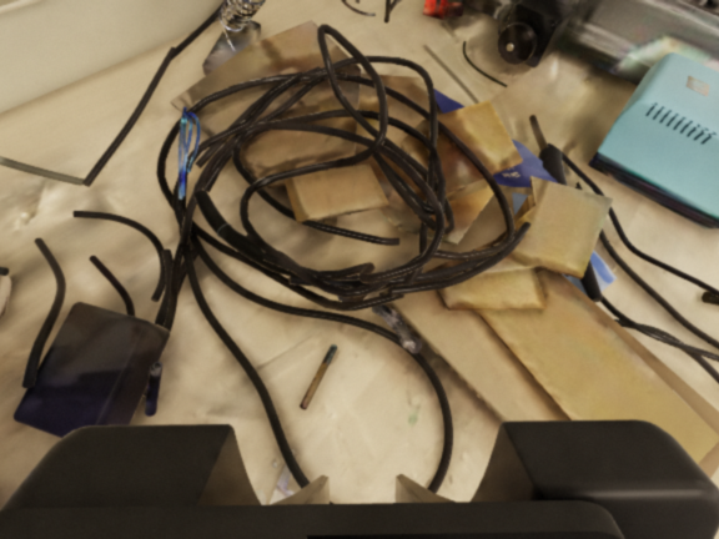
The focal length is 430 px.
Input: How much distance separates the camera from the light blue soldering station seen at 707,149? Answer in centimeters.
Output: 35.5 centimeters
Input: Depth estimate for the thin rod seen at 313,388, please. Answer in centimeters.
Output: 27.3 centimeters
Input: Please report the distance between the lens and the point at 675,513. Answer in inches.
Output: 1.7 inches
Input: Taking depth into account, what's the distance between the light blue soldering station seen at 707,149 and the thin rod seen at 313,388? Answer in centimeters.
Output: 37.4 centimeters
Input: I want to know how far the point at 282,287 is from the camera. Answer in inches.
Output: 12.4 inches
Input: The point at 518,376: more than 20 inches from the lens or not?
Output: nope
